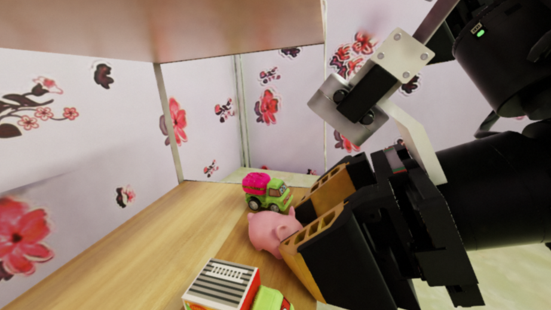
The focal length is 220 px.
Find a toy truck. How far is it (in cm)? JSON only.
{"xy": [262, 193], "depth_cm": 22.7}
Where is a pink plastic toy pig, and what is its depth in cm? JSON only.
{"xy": [262, 235], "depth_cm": 16.5}
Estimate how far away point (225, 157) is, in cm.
73.6
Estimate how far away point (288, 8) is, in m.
0.111
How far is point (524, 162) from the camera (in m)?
0.100
